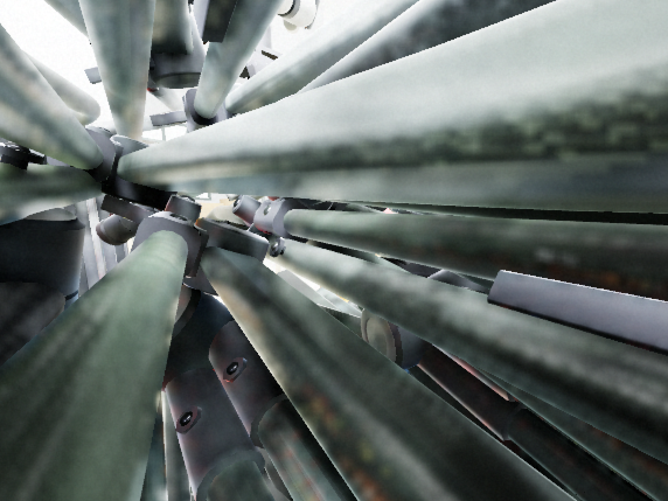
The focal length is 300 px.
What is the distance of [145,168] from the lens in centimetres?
14.6

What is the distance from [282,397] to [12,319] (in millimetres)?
78

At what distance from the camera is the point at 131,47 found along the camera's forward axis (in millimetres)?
117

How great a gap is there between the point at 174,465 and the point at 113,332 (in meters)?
0.262

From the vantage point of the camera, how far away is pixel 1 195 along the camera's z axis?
92 millimetres

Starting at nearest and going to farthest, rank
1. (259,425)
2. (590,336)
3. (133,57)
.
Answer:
1. (590,336)
2. (259,425)
3. (133,57)

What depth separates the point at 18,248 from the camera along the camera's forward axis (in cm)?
11.0

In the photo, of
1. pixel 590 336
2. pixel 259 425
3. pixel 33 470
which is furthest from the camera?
pixel 259 425

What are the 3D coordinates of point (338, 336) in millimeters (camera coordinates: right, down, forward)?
(2, 25, 81)

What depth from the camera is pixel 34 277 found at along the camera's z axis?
0.115 m

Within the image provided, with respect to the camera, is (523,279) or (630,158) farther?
(523,279)

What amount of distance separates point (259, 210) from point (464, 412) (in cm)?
19.2

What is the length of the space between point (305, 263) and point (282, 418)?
0.237ft

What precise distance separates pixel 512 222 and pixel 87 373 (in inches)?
3.21

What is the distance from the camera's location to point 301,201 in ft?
0.686

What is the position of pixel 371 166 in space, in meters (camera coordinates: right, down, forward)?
(0.006, -0.012, 0.046)

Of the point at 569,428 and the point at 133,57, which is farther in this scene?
the point at 133,57

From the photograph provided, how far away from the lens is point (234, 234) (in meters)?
0.165

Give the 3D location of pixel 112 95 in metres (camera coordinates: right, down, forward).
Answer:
(-0.110, -0.077, 0.176)

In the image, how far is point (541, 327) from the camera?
5.4 cm

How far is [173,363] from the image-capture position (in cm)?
14.5

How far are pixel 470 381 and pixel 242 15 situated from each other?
0.618ft

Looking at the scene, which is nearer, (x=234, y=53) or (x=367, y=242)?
(x=367, y=242)
